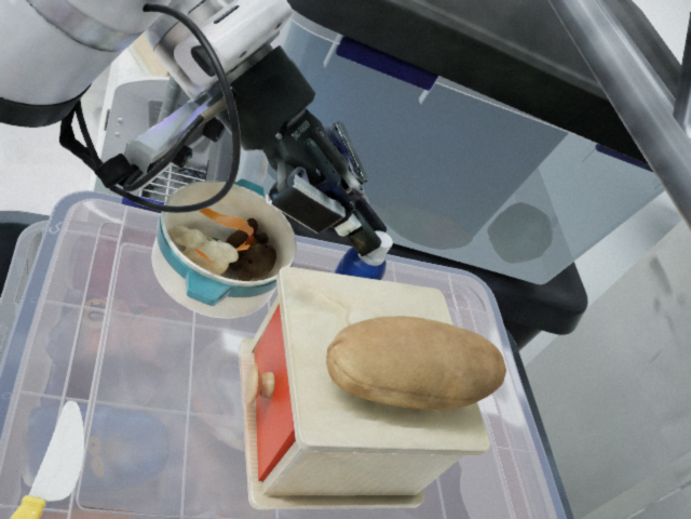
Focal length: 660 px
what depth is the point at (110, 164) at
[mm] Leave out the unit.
483
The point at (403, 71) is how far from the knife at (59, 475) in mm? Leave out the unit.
441
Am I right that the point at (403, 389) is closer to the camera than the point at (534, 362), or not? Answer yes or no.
Yes.
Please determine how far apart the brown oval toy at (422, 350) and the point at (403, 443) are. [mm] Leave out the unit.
69
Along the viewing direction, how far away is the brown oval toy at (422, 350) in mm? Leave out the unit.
433
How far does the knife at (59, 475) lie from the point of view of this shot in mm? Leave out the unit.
448
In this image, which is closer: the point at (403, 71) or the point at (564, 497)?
point at (403, 71)
